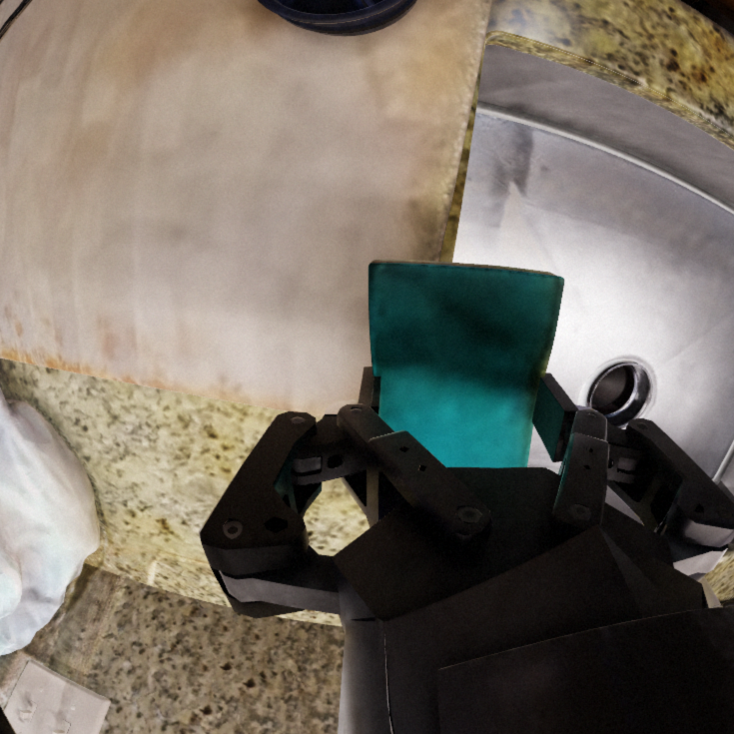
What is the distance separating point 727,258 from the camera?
32.1 cm

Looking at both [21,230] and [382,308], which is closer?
[382,308]

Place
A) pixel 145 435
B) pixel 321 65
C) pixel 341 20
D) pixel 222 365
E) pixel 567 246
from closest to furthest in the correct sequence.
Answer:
pixel 341 20 < pixel 321 65 < pixel 222 365 < pixel 145 435 < pixel 567 246

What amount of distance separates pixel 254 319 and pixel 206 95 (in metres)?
0.124

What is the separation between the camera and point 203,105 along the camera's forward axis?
0.523 ft

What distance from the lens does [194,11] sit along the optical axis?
13.7 centimetres

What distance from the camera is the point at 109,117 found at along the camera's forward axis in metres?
0.160

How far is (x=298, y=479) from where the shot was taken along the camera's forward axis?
122mm

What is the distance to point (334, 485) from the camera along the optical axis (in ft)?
0.926

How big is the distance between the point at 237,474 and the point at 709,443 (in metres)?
0.628

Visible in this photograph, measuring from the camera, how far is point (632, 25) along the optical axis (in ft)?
0.464

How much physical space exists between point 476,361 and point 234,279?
12.7 centimetres

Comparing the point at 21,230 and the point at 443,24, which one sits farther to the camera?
the point at 21,230

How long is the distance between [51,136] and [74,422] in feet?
0.769

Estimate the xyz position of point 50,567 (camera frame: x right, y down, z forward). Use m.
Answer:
(-0.300, 0.172, 0.249)

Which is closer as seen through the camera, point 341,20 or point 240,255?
point 341,20

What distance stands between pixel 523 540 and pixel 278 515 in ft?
0.178

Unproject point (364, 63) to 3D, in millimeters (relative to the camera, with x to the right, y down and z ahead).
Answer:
(-5, -144, 149)

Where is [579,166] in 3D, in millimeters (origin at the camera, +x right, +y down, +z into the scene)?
(201, -202, 313)

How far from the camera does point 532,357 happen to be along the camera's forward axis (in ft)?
0.496

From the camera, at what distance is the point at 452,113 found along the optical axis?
0.155 meters

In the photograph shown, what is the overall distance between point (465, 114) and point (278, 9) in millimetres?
99

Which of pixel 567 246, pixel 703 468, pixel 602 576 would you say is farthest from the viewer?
pixel 703 468
